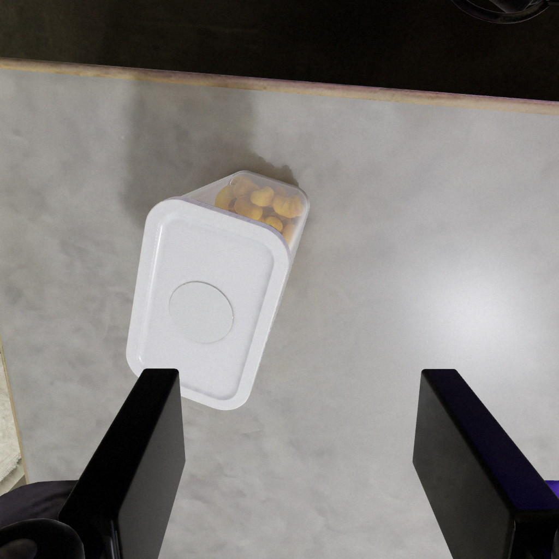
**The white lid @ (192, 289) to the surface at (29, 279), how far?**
337 mm.

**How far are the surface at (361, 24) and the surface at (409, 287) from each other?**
828 mm.

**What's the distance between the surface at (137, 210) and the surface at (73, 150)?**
90 mm.

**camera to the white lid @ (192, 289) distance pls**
335 mm.

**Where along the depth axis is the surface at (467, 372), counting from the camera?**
490 mm.

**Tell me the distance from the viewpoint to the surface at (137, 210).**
499 mm.

